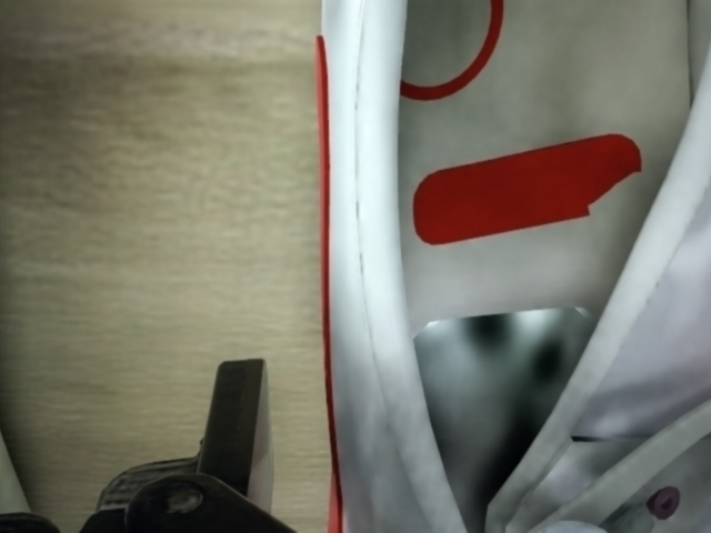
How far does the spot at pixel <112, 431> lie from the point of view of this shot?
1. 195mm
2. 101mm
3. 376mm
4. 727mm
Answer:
1. 195mm
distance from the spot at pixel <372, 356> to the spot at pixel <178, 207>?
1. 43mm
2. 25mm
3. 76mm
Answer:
3. 76mm
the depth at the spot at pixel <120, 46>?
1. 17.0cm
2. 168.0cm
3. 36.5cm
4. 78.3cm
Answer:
1. 17.0cm
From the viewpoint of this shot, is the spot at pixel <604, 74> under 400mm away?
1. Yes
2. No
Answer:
1. Yes
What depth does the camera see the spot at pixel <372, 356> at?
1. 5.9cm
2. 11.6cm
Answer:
2. 11.6cm
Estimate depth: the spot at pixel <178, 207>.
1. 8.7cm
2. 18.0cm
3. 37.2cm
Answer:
2. 18.0cm
